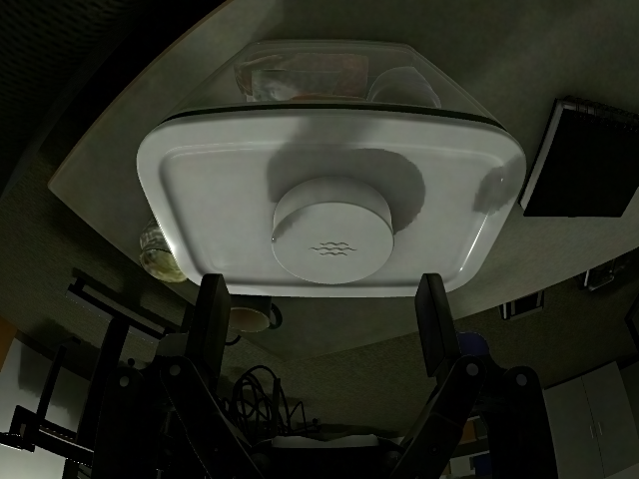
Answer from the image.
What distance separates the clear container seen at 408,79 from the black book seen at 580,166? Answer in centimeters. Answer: My estimate is 26.4 cm.
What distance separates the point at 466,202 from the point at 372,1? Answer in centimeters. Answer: My estimate is 17.3 cm.
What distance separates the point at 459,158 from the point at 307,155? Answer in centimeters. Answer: My estimate is 5.8 cm.
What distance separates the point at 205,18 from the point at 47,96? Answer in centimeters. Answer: My estimate is 26.1 cm.
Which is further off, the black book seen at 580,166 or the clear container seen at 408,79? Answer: The black book is further.
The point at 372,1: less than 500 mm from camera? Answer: yes
